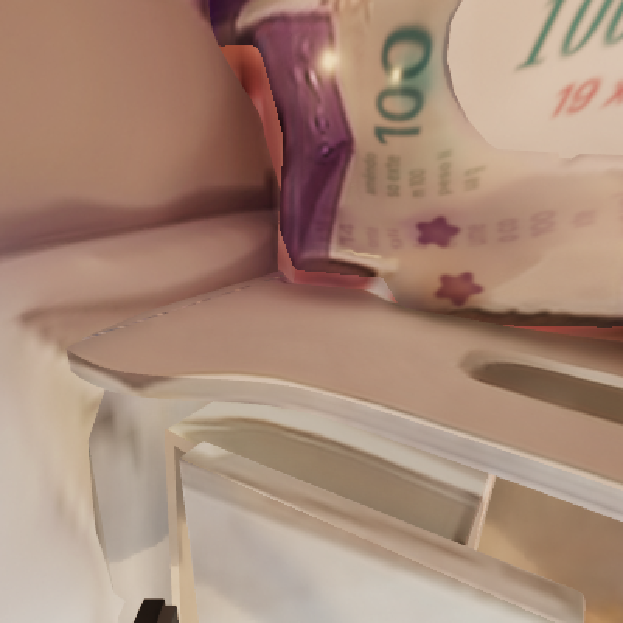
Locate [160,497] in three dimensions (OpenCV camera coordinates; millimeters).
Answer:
(-43, 54, 126)

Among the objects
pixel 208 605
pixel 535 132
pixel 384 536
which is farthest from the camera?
pixel 535 132

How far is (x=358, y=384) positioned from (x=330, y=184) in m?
0.074

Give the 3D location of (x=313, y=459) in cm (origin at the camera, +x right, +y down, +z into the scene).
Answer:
(0.0, 3.5, 10.5)

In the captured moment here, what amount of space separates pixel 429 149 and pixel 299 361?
0.273ft

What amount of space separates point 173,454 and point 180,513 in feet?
0.065

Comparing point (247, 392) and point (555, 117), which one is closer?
point (247, 392)

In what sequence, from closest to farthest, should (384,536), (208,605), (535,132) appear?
1. (384,536)
2. (208,605)
3. (535,132)

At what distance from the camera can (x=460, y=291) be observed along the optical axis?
0.132m

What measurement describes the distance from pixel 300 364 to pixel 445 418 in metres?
0.031

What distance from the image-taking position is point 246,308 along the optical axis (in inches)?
5.00

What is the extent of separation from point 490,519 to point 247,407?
109 millimetres

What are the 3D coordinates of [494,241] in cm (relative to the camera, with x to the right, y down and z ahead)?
(5.2, -2.0, 13.2)

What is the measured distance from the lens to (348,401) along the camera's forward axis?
0.269ft

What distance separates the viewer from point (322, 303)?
0.137m

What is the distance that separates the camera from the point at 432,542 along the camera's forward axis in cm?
7.4

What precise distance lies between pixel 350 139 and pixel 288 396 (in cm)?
8.9

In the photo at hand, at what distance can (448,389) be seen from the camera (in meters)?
0.090

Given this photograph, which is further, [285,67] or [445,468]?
[285,67]

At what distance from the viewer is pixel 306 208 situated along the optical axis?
0.139 metres

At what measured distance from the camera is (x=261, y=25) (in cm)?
13.0

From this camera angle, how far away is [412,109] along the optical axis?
0.139 meters

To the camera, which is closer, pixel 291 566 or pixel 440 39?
pixel 291 566
